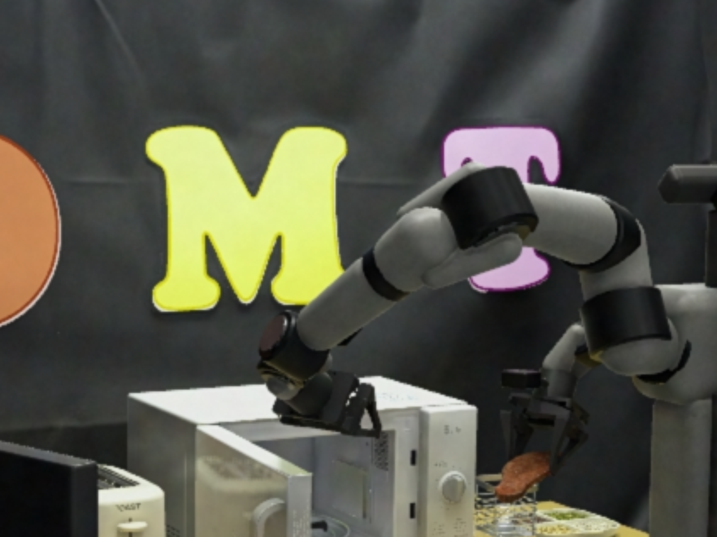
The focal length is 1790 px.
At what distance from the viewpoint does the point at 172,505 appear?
2514 mm

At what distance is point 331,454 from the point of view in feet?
9.003

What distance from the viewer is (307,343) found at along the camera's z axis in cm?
195.1

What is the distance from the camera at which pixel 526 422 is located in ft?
8.270

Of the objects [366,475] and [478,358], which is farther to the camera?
[478,358]

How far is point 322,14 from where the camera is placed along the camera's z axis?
292.9cm

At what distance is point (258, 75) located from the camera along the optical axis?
2.941 meters

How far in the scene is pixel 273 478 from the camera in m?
2.134

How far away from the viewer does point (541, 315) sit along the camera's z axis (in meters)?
3.232

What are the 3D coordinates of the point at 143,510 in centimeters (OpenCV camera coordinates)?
(-28.5, 32.2, 238.3)

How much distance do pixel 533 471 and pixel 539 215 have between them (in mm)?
675

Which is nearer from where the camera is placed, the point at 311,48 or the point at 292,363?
the point at 292,363

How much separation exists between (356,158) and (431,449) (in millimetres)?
668

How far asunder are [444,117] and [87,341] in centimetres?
74.8

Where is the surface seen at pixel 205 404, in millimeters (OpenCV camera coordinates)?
(-217, 194, 2564)

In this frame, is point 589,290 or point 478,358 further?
point 478,358

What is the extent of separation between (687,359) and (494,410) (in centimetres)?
120.5

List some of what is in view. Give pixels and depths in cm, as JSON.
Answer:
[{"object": "white divided plate", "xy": [592, 536], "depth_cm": 282.1}]
